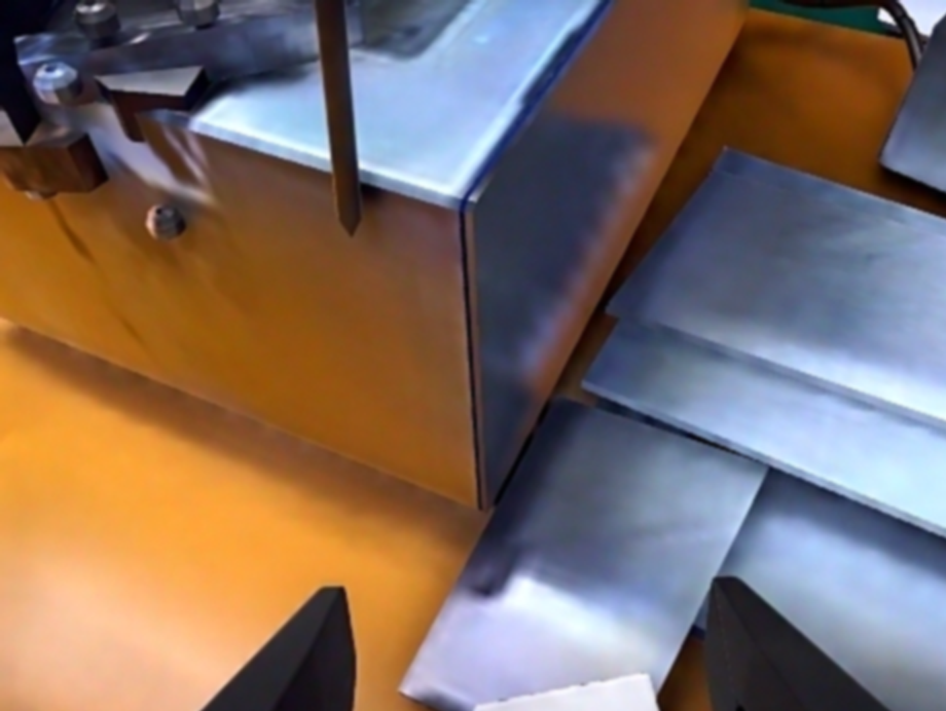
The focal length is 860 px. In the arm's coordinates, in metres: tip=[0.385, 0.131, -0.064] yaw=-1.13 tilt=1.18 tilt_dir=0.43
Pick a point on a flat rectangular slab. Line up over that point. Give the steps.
Flat rectangular slab: at (532, 616)
Going straight down, the gripper lands at: (525, 697)
Error right in the image ≈ 0.001 m
Error up in the image ≈ 0.014 m
Image right, in the arm's axes = (cos(yaw), sin(yaw)) = (cos(-1.13), sin(-1.13)) = (0.427, -0.904)
Image up, in the arm's axes = (-sin(yaw), cos(yaw)) = (0.904, 0.427)
Move = error right · image right + error up · image up = 0.001 · (0.427, -0.904) + 0.014 · (0.904, 0.427) = (0.013, 0.005) m
Goal = tip + move = (0.385, 0.131) + (0.013, 0.005) = (0.398, 0.136) m
Length of the move = √(0.013² + 0.005²) = 0.014 m
Lined up to begin with (within 0.02 m)? 0.014 < 0.02, so yes
